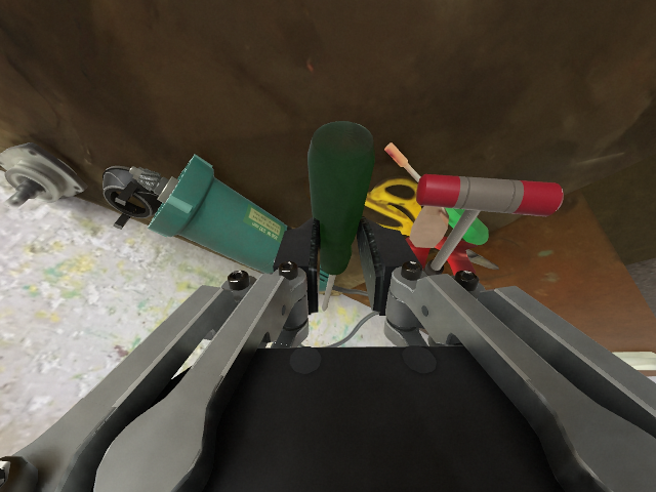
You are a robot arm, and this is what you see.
What is the depth value of the red headed mallet seen at (x=472, y=195)? I need it in cm. Round it. Roughly 20 centimetres
In terms of depth, which comes first from the camera: the grey bearing cover seen at (x=49, y=186) or the green handled screwdriver seen at (x=332, y=154)? The green handled screwdriver
Is the separation between the point at (x=226, y=305) and the camera under 9 centimetres? Yes
How far into the scene is the point at (x=224, y=98), counting from the camera? I need it in cm. Round it. Roughly 20 centimetres
